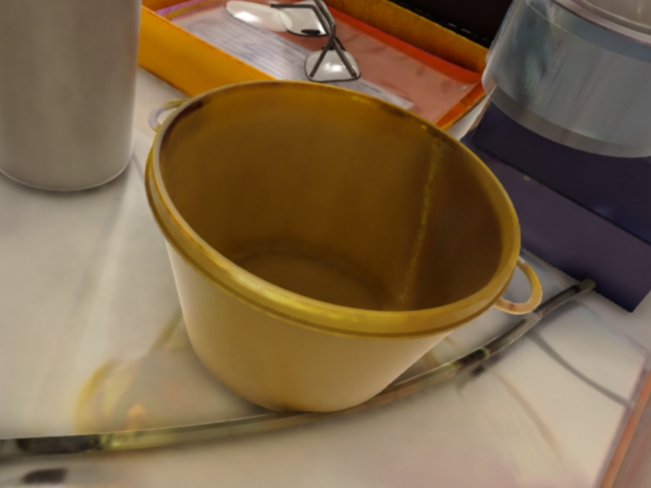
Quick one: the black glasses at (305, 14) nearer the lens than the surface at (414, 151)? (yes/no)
No
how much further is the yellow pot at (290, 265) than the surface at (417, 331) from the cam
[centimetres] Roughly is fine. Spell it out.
Twelve centimetres
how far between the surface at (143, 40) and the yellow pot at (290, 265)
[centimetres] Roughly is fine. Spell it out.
Nineteen centimetres
